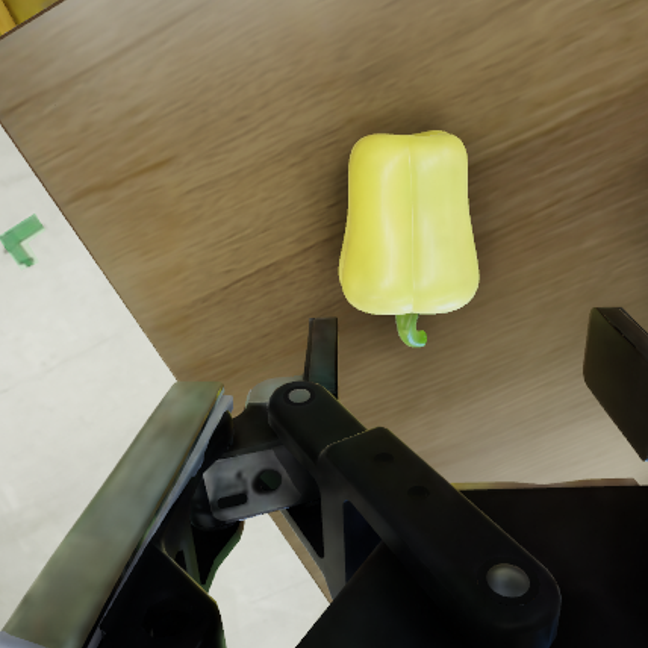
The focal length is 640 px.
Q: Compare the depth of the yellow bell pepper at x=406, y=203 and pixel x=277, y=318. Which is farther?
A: Pixel x=277, y=318 lies farther out.
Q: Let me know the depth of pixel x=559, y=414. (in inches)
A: About 10.3 in.
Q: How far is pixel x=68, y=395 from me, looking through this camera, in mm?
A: Around 1084 mm.
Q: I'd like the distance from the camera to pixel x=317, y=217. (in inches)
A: Depth: 9.0 in.
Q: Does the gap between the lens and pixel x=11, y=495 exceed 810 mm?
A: yes
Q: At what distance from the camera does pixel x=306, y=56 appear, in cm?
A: 20.7 cm, roughly.
